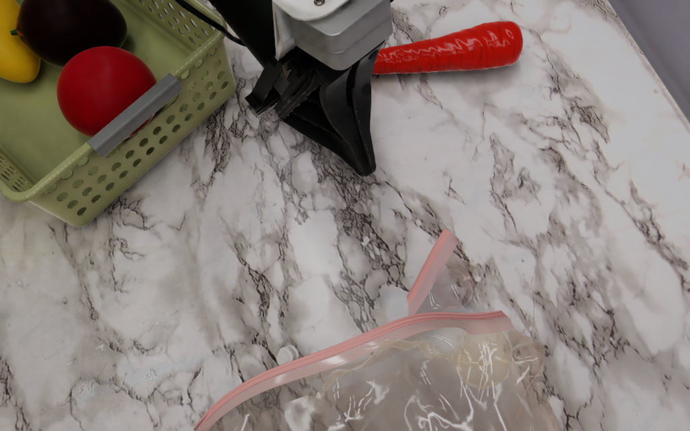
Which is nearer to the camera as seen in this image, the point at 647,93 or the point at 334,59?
the point at 334,59

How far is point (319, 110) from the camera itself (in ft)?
1.25

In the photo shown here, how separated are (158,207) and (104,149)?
82mm

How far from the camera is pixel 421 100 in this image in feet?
1.58

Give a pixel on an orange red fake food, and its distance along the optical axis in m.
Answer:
(455,48), 0.463 m

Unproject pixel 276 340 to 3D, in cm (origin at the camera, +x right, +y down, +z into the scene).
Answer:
(-5.3, 9.7, 40.3)

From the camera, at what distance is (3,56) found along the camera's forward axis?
1.533 ft

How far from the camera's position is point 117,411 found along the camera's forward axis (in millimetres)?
387

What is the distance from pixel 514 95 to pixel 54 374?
45.5 centimetres

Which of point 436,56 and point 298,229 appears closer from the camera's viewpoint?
point 298,229

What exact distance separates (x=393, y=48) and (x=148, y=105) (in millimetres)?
224

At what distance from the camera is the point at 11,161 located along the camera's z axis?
0.47 m

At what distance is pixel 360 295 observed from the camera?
0.41m

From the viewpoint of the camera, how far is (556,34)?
19.84 inches

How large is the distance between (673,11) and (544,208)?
0.21 meters

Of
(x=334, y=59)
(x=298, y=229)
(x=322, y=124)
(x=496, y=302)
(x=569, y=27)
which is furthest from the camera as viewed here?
(x=569, y=27)

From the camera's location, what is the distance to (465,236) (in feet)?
1.41

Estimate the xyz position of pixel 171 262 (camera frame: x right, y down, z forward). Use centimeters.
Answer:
(-14.5, 3.9, 43.0)
